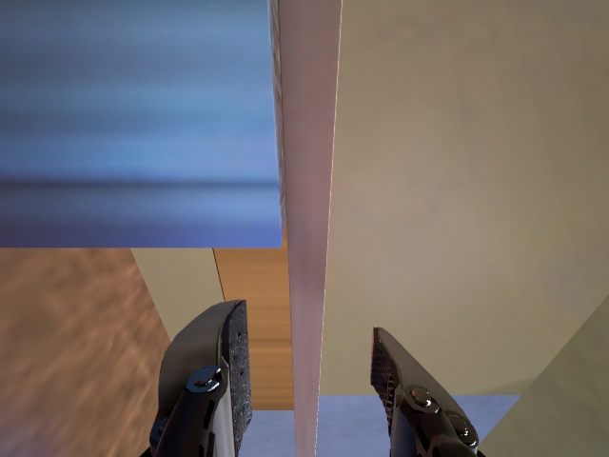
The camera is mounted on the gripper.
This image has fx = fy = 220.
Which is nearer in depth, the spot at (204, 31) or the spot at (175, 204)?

The spot at (204, 31)

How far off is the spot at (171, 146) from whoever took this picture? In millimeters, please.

78mm

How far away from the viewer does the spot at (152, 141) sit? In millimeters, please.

78mm

